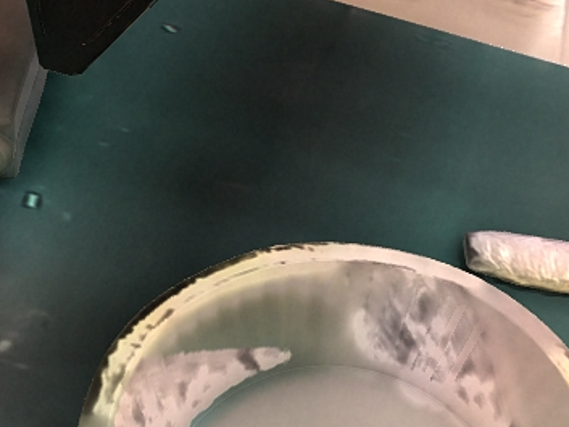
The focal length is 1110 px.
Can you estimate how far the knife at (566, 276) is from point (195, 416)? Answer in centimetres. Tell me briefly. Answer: That's roughly 13 centimetres.
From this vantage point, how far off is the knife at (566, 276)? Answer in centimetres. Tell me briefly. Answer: Maybe 36 centimetres.
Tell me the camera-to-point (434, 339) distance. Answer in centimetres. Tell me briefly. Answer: That's 32 centimetres.
